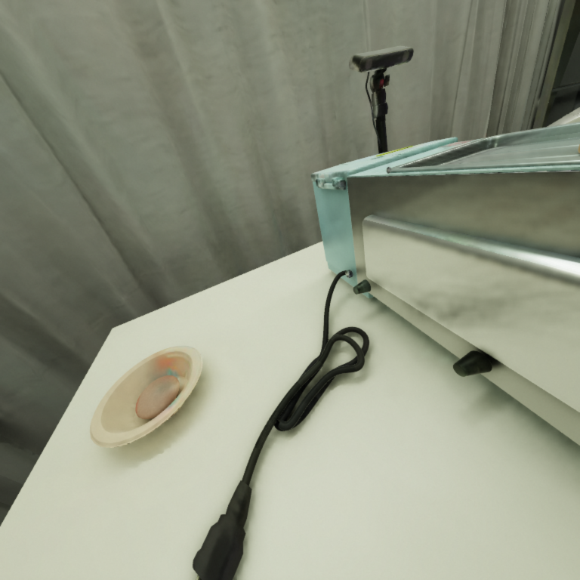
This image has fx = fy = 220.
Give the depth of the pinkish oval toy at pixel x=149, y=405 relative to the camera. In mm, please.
Estimated at 289 millimeters.
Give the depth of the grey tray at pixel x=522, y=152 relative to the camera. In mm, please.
Estimated at 197 millimeters.
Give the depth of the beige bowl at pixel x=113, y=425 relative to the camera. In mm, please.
Estimated at 276 millimeters.
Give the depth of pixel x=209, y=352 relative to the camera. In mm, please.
Estimated at 381 millimeters.
